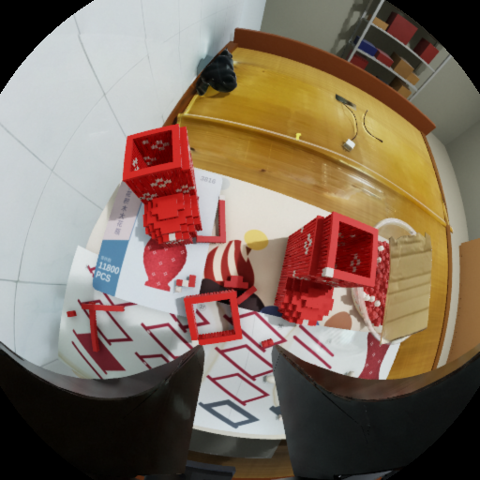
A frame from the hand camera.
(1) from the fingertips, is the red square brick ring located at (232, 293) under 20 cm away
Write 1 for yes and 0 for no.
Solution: 1
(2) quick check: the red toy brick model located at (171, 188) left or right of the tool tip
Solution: Left!
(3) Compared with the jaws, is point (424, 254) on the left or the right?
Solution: Looks like right.
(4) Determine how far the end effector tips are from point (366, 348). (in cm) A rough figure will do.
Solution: Something like 25 cm.
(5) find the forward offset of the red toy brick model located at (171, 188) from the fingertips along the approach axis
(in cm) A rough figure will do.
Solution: Around 12 cm forward.
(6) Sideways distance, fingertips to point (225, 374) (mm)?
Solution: From here, 16 mm to the left.
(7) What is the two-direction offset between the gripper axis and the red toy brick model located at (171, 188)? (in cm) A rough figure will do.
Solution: Move 7 cm to the left and 7 cm up.
